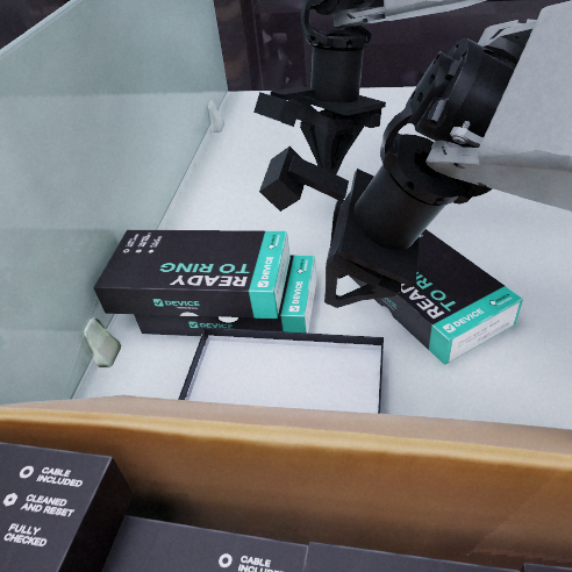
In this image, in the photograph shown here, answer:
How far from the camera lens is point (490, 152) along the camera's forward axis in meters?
0.29

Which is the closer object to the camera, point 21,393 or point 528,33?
point 528,33

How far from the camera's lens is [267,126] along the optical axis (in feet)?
3.34

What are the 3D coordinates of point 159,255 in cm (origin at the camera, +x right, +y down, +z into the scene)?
(-14.3, -3.4, 61.6)

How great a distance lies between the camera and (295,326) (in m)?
0.59

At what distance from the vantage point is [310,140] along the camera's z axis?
0.65 metres

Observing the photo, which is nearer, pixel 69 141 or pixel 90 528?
pixel 90 528

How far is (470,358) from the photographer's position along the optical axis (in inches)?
22.30

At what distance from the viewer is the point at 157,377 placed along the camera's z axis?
58.8 centimetres

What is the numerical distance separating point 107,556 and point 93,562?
0.01 m

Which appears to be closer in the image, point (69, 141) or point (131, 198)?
point (69, 141)

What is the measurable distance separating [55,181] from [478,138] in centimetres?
39.7

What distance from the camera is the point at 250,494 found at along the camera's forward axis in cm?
33.2

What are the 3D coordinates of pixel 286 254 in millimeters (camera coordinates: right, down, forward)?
(1, -37, 626)

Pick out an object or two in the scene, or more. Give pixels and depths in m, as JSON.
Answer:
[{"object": "box", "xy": [154, 261], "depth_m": 0.609}]

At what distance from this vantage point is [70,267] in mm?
556

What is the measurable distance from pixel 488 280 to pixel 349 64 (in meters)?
0.28

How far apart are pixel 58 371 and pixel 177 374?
11.9 cm
